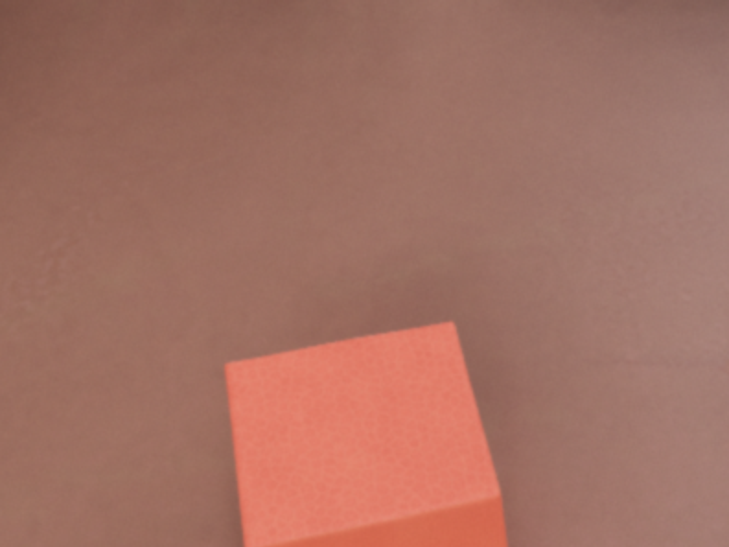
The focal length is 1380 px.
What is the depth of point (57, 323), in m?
0.453
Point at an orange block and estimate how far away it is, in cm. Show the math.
Pixel: (402, 433)
Edge pixels: (241, 525), (495, 474)
Apparent span = √((495 - 241)² + (525 - 474)²) = 259 px
True span ≈ 6.0 cm
Distance = focal length × true span / apparent span = 1380 × 6.0 / 259 = 32.0 cm
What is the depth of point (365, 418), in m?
0.342
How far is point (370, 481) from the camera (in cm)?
32.9
